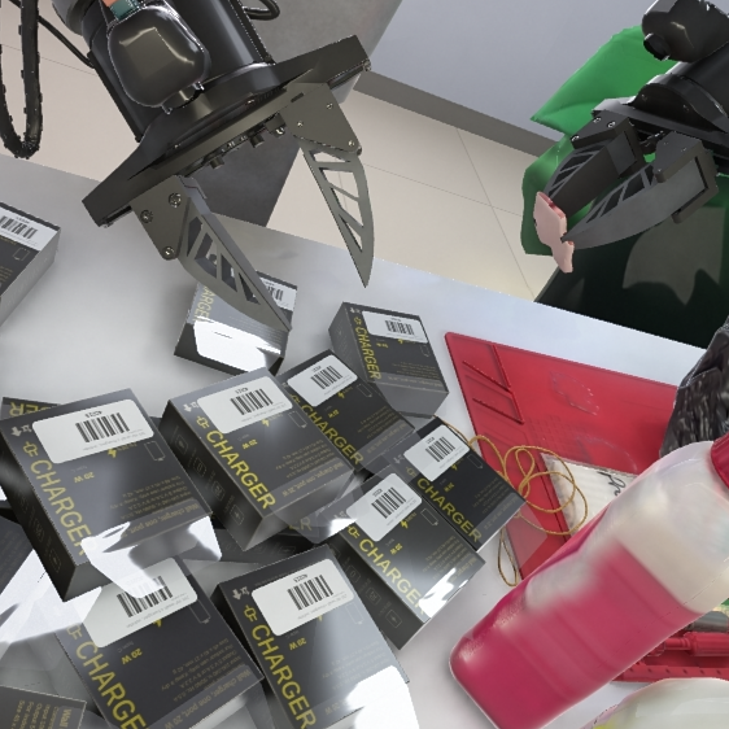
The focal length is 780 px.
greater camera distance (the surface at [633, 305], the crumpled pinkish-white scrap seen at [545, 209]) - The surface at [633, 305].
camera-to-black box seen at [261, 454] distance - 17.6 inches.
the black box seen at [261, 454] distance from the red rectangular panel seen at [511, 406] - 12.2 inches.
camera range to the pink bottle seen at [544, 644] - 16.4 inches.
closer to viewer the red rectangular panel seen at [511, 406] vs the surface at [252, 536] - The surface at [252, 536].
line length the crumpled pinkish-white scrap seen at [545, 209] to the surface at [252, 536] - 10.3 inches.
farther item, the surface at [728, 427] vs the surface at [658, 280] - The surface at [658, 280].
